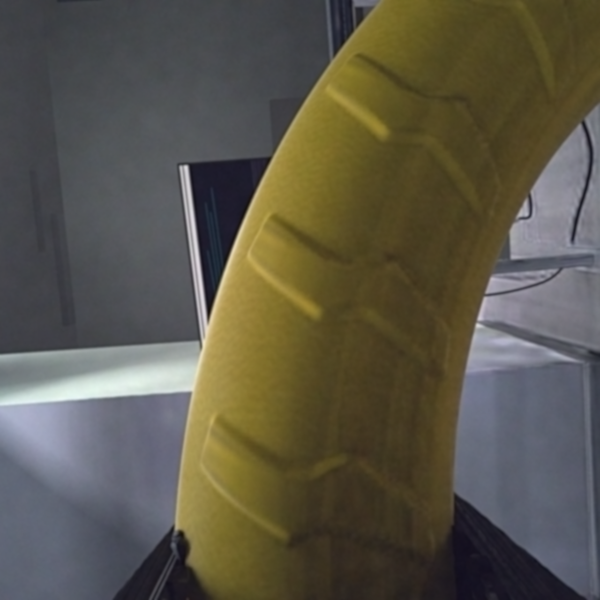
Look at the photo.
Operator: Ranking the point at (475, 17) and the point at (510, 266) by distance from the camera, which comes out farther?
Robot: the point at (510, 266)
Operator: How far is the point at (464, 11) to the point at (597, 393)?
Robot: around 176.8 centimeters
Operator: What is the distance between the camera and the point at (439, 210)?
Robot: around 7.6 centimeters
Operator: Who's closer to the camera, the point at (429, 507) or the point at (597, 393)?
Robot: the point at (429, 507)
Operator: How far from the camera would you say the point at (575, 56) is?
Robot: around 8.5 centimeters
Operator: Need depth of the point at (464, 11) from the camera.
Robot: around 8.2 centimeters
Operator: Determine the distance from the point at (439, 210) to the point at (510, 266).
Robot: around 162.0 centimeters
